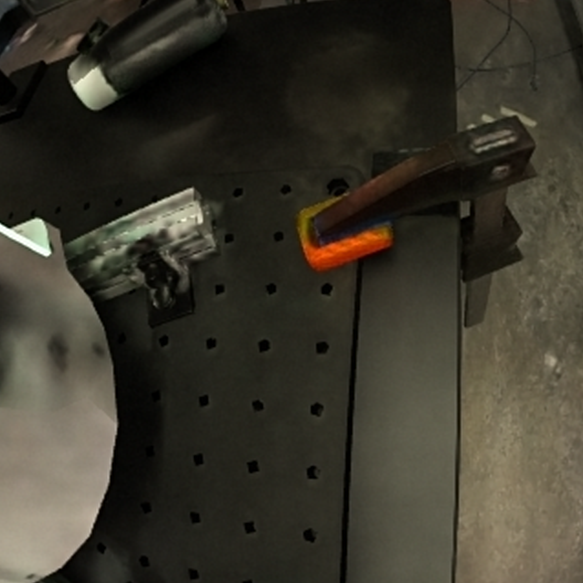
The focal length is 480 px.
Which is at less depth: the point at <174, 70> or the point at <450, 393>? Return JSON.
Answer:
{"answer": "point at <450, 393>"}
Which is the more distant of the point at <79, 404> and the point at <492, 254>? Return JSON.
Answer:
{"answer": "point at <492, 254>"}
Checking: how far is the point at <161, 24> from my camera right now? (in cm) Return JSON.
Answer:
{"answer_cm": 27.3}
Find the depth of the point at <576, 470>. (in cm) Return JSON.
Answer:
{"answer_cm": 83.4}
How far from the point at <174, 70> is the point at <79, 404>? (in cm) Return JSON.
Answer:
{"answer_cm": 24.4}
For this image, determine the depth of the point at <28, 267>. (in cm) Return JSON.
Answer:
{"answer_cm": 17.3}
